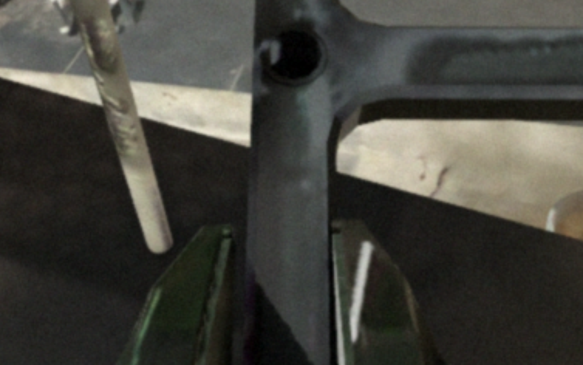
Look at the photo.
1. Checking: how far is the spot at pixel (347, 65) from the spot at pixel (336, 237)? Report lengths in cm. Round it. Number only.
3
2. Find the distance between the spot at pixel (415, 344) and the camera. Report lengths in cm. Round it. Number only.
7
3. Is the spot at pixel (347, 65) less than 8cm away from where the picture was taken? Return a boolean.
false
4. How far do you reckon the spot at pixel (289, 277) is from the spot at pixel (300, 51)? Report lengths in cm. Round it. Number only.
4
